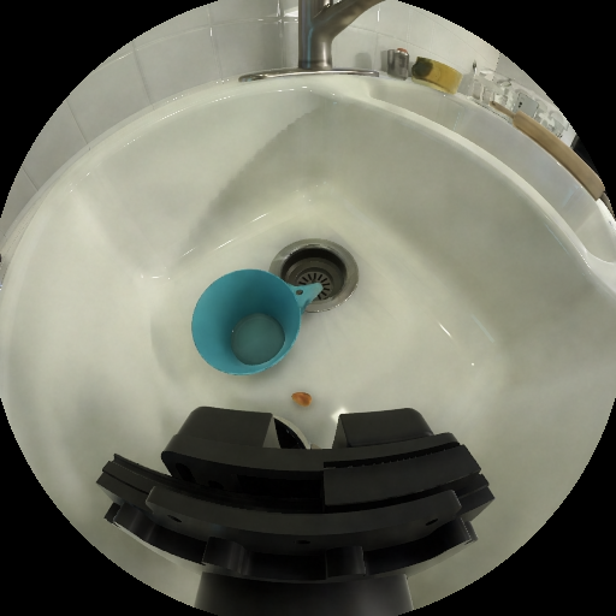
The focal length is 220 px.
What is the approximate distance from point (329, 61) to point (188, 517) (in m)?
0.425

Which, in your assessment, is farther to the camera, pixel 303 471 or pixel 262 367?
pixel 262 367

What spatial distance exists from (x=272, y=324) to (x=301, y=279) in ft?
0.327

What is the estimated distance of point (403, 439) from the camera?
0.117 ft

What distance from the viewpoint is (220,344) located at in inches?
7.89

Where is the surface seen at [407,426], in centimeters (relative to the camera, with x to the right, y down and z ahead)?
(2.1, 2.5, 3.9)

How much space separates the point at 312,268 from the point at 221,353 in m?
0.178

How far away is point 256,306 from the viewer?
0.229 metres

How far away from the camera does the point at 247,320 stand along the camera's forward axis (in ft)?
0.782

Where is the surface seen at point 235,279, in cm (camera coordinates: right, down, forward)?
(-6.9, -2.7, 20.1)

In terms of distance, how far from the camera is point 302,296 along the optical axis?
0.188 metres

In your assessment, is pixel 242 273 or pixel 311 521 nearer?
pixel 311 521

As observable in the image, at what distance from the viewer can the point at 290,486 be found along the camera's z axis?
0.033 m

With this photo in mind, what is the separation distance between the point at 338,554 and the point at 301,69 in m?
0.412

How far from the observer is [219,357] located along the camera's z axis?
0.583 feet

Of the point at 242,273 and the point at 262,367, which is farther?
the point at 242,273

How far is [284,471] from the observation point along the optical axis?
0.094ft
